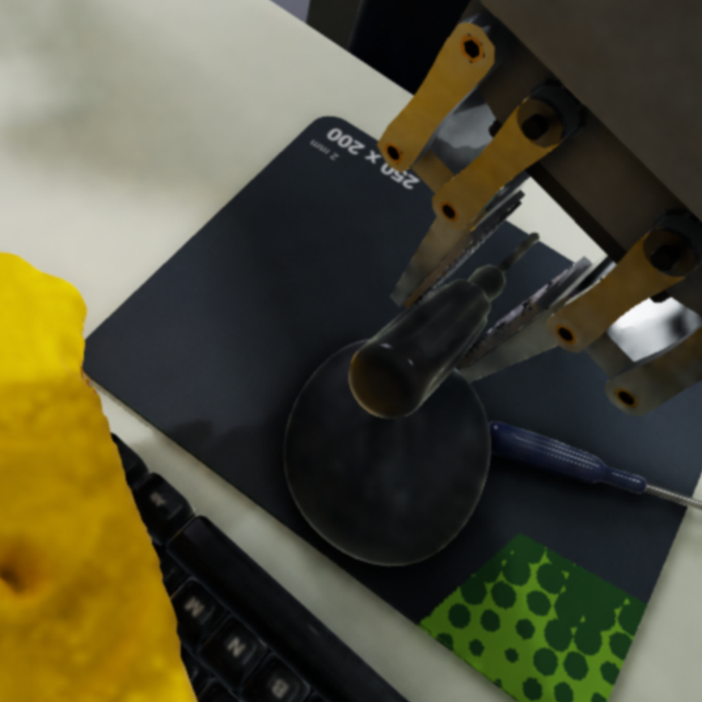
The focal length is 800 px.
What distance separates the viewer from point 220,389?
0.335 m

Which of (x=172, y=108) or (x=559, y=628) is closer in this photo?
(x=559, y=628)

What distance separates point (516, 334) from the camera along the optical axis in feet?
0.711

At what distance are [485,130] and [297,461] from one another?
0.158 metres

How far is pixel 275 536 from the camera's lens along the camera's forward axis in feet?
1.032

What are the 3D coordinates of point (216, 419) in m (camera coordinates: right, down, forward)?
(-0.056, 0.028, 0.329)

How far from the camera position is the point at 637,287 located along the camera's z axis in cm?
16.6

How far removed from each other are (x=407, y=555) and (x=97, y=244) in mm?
194

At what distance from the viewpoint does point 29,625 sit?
0.230m

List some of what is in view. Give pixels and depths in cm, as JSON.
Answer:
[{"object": "black handled screwdriver", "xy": [417, 345], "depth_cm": 21.8}, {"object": "blue handled screwdriver", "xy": [557, 453], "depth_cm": 33.9}]

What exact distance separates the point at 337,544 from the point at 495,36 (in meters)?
0.205

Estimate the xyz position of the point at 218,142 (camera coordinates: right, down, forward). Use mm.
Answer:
(-69, -108, 402)

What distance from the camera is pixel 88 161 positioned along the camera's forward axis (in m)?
0.380

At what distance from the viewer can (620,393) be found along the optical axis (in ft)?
0.637

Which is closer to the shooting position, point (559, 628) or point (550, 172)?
point (550, 172)

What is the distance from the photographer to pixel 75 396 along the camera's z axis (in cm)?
26.8

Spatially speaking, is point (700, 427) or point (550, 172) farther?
point (700, 427)

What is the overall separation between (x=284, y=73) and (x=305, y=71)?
0.012 metres
